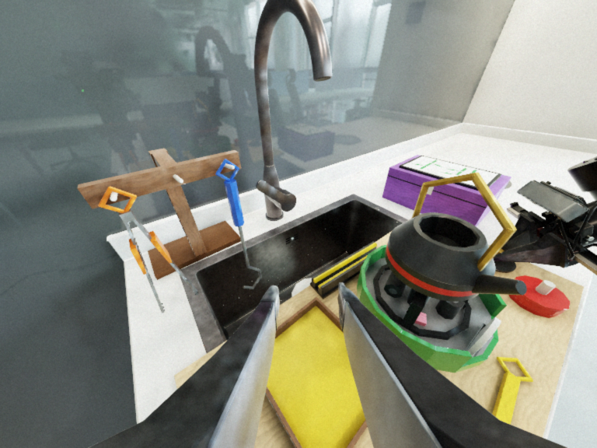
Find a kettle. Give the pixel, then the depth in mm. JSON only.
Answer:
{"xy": [451, 265], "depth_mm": 188}

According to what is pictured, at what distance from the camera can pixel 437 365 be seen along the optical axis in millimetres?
214

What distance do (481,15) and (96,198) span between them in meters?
1.327

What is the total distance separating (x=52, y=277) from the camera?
1.237 feet

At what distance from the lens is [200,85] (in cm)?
37.3

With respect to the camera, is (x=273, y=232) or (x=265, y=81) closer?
(x=265, y=81)

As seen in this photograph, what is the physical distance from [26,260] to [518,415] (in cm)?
70.9

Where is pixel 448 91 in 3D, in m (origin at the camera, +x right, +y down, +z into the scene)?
(0.663, -0.587, 0.910)

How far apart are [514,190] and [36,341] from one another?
49.07 inches

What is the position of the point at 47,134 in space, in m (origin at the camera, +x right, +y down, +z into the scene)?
(-0.360, -0.129, 0.295)

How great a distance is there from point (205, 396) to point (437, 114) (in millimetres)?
1248

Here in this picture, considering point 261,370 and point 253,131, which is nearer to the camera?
point 261,370

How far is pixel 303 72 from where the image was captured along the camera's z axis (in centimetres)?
47.6

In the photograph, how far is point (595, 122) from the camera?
83.5 cm

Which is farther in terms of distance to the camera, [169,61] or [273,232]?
[273,232]

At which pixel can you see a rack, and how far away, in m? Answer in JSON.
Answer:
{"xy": [227, 236], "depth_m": 0.460}

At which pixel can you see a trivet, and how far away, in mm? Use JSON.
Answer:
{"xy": [413, 311], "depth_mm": 220}

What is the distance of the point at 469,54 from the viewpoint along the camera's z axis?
0.868 m

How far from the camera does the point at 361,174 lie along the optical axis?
0.748 meters

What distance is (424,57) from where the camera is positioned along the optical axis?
2.322 ft
